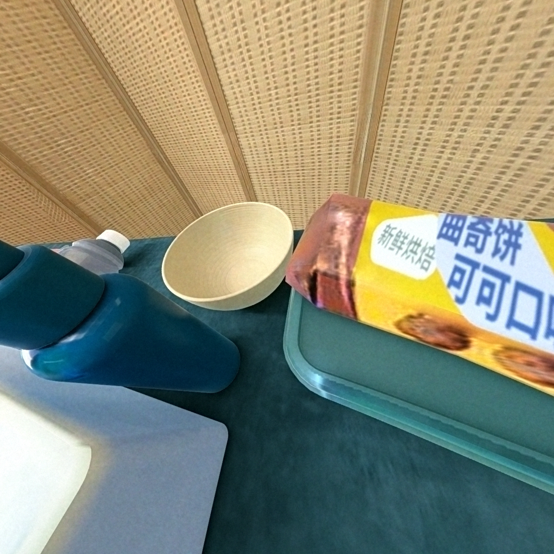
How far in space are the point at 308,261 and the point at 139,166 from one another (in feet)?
3.93

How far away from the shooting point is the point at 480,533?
0.08 meters

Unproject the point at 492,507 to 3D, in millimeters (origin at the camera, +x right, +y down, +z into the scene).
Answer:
(105, 112, 83)

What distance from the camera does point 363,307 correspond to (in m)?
0.08

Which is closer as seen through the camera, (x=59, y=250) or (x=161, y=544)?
(x=161, y=544)

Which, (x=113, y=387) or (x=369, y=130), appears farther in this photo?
(x=369, y=130)

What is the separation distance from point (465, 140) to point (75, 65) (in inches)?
50.24

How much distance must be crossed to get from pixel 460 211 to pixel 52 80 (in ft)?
4.59

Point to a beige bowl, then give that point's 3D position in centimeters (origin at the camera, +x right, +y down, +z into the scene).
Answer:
[224,252], at (-6.4, -3.0, 20.7)

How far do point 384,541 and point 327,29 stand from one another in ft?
2.58

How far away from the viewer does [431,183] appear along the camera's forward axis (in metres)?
0.47

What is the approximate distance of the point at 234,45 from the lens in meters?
0.48

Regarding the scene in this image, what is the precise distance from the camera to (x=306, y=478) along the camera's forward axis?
0.330 ft

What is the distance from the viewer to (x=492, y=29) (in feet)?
0.94

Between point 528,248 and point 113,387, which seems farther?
point 113,387

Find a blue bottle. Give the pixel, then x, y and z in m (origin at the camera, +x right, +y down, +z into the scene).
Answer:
[118, 353], at (-0.055, 0.027, 0.059)

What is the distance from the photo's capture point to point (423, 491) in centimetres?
9.0

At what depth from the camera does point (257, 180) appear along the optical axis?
0.78 metres

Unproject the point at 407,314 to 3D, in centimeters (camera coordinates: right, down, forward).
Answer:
(5.0, 1.4, 6.6)
